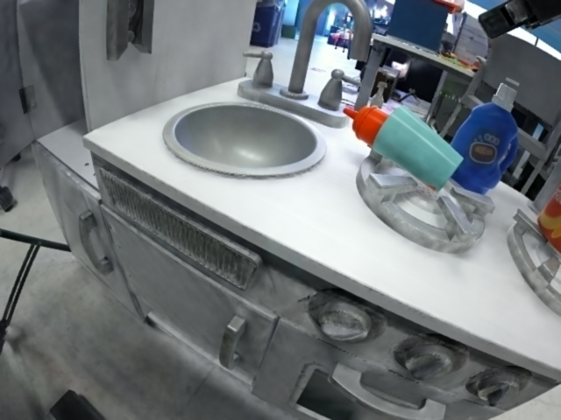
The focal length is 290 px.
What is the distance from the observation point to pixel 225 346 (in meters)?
0.256

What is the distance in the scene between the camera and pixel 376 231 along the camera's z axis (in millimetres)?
197

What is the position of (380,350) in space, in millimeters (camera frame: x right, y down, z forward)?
(78, 109, 194)

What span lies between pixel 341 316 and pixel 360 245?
0.161 feet

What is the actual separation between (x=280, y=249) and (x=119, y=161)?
0.517 feet

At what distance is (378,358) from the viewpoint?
20.1cm

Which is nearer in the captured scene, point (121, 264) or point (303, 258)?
point (303, 258)

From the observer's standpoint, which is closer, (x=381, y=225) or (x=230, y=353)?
(x=381, y=225)

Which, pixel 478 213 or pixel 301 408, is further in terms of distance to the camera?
pixel 301 408

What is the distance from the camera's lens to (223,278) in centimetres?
22.7

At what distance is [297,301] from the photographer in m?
0.206

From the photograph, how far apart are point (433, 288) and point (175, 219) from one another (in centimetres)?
19.5

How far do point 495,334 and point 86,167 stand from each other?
1.545 feet

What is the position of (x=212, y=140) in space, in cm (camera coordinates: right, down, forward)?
(-8.1, -8.3, 32.8)

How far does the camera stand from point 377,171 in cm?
26.4

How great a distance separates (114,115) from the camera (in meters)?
0.258

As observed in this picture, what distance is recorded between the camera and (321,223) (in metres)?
0.193
